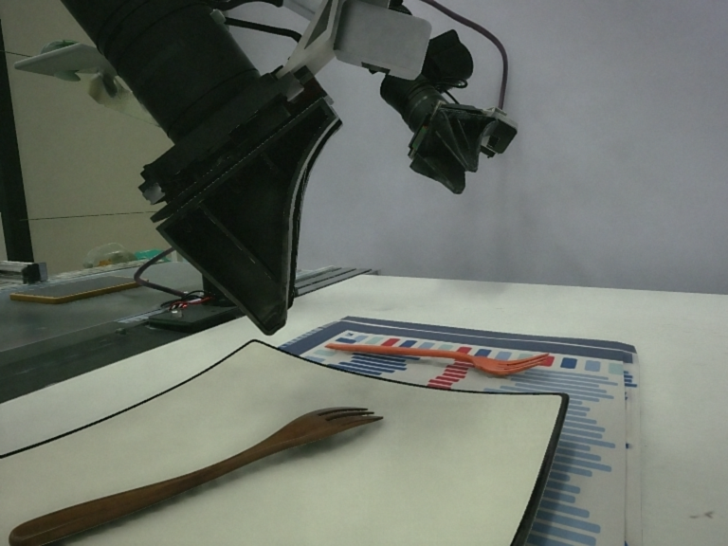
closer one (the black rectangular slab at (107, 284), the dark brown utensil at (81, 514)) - the dark brown utensil
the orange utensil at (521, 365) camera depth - 36.3 cm
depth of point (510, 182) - 76.9 cm
